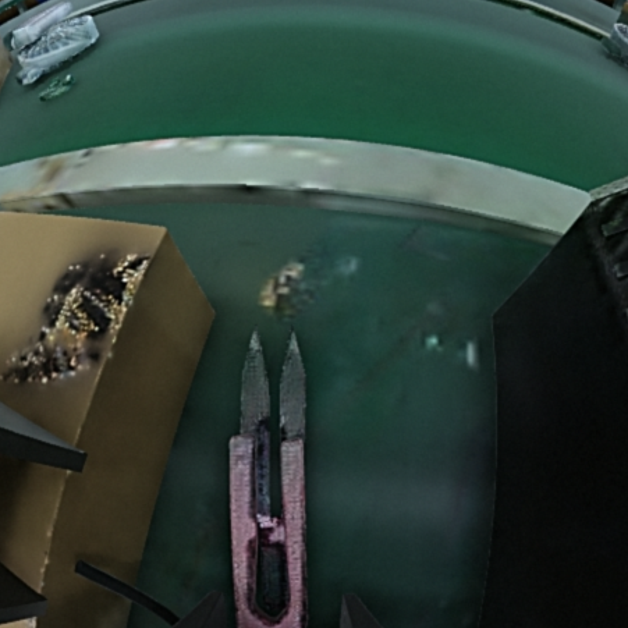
How big is the sideways gap from the hand to the spot at pixel (x=113, y=231), and which way? Give it in centimetres. -> 4.4 centimeters left
How much must you move, and which ways, to put your fingers on the pink thread snips? Give it in centimetres. -> 1.0 centimeters left / 2.9 centimeters up / 2.2 centimeters forward
Distance, please: fingertips to the spot at pixel (x=63, y=259). Give it in centimetres. -> 11.0 centimeters
Is the gripper to the left of the spot at pixel (x=139, y=424) in the image? -> no
